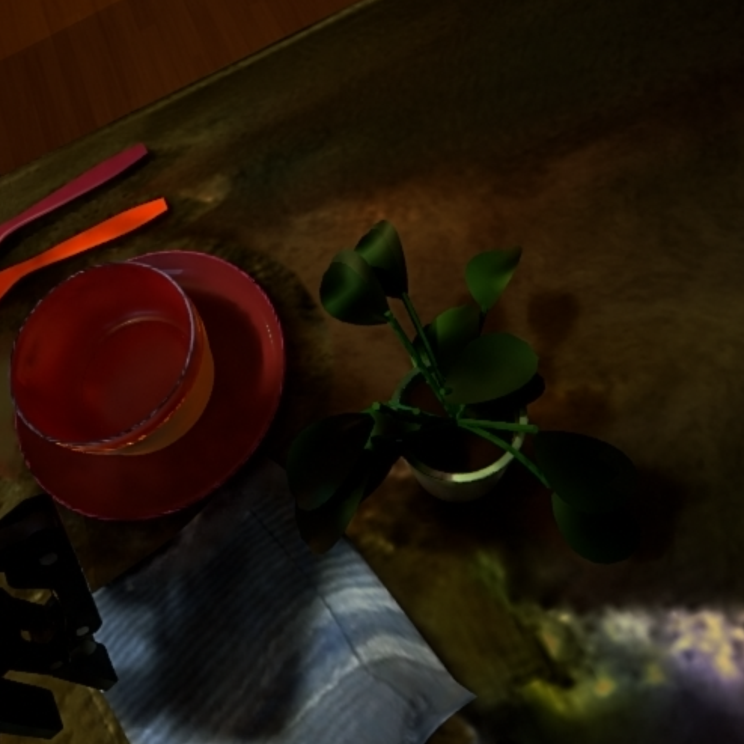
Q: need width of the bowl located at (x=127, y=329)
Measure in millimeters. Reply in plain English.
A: The real width of the bowl located at (x=127, y=329) is roughly 122 millimetres.
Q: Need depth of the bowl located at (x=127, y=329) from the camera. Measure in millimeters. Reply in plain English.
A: The z-distance from the camera to the bowl located at (x=127, y=329) is 417 millimetres.
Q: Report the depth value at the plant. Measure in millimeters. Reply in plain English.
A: Seen from the camera, the plant lies at a depth of 267 millimetres.
